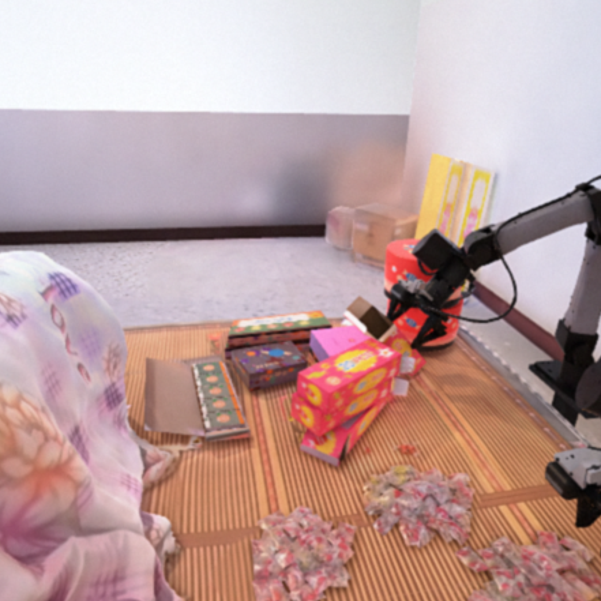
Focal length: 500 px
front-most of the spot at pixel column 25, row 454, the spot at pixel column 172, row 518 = The spot at pixel column 25, row 454.
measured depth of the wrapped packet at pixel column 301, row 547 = 69.7 cm.
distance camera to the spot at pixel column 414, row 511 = 76.7 cm.
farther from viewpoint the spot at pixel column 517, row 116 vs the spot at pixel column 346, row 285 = The spot at pixel column 346, row 285.
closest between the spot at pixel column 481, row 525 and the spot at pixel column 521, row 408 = The spot at pixel column 481, row 525.
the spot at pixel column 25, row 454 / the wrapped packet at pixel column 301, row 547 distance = 40.3 cm.
